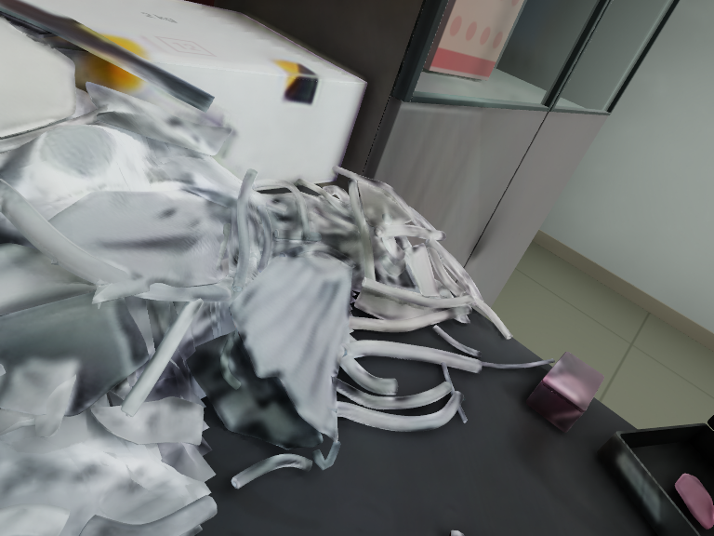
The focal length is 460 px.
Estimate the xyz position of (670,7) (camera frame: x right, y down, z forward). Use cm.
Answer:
(72.1, -59.7, 106.4)

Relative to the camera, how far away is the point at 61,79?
0.265 meters

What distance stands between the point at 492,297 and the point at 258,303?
4.208 ft

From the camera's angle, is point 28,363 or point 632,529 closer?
point 28,363

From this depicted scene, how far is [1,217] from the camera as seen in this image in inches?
7.22

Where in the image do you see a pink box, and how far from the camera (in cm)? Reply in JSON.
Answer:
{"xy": [571, 397], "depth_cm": 32.2}

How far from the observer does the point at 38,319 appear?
17.3 centimetres

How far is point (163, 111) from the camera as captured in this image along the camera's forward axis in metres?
0.351

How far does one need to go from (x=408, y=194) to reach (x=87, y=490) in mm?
524

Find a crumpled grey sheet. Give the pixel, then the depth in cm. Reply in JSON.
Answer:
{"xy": [287, 333], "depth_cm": 27.0}

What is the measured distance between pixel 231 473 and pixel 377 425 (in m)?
0.090

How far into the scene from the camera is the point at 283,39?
556mm

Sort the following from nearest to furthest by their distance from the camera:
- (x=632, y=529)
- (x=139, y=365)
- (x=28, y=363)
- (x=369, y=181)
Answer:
(x=28, y=363) → (x=139, y=365) → (x=632, y=529) → (x=369, y=181)

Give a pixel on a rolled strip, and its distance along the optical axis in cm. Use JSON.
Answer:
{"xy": [403, 426], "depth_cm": 28.0}

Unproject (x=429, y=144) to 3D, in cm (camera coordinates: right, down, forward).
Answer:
(9.4, -15.8, 59.5)

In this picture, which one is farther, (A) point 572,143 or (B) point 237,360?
(A) point 572,143

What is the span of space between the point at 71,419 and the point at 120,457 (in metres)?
0.028

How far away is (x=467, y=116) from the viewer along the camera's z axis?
0.626m

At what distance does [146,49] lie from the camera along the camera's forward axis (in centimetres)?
34.2

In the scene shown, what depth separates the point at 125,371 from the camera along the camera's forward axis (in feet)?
0.621
